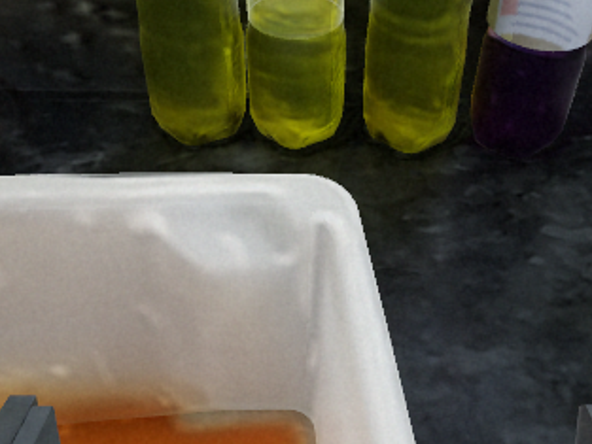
So how far away from us is the point at (25, 290) in this picture, in millimetres? Digits only. -> 271
depth from camera for the yellow detergent bottle at (208, 93)
Answer in millimetres. Digits only. -> 431
which one closer to camera, the point at (93, 193) or the point at (383, 242)? -> point at (93, 193)
Give me the direct distance from the point at (25, 290) to the yellow detergent bottle at (208, 93). Answer in millimetres. Digits only. -> 195
depth of the half full yellow bottle at (292, 65)
Answer in millimetres. Digits only. -> 412
At what distance from the camera does the point at (490, 397) appear, in millimetres? Digits only. -> 341
From the camera's point of view, which is nearer: the point at (545, 329) or the point at (210, 354)? -> point at (210, 354)
